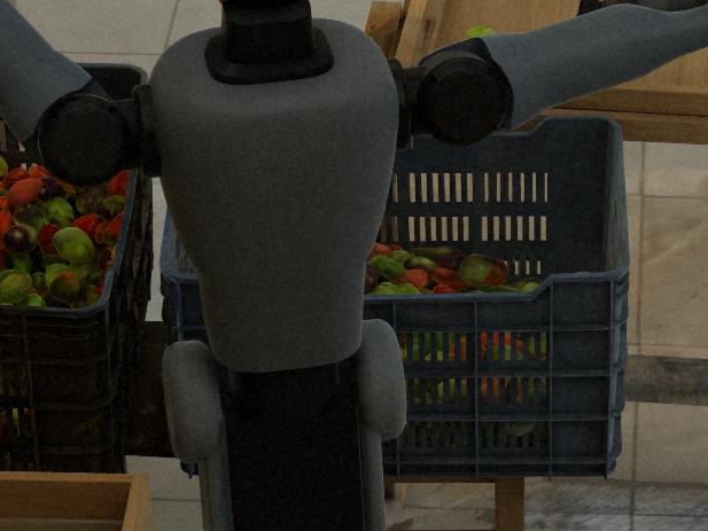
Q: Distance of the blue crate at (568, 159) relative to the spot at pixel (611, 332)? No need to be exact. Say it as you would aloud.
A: thirty-eight centimetres
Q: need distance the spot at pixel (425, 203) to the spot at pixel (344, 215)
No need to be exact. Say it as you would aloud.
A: seventy-seven centimetres
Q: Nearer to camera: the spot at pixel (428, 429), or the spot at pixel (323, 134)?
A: the spot at pixel (323, 134)
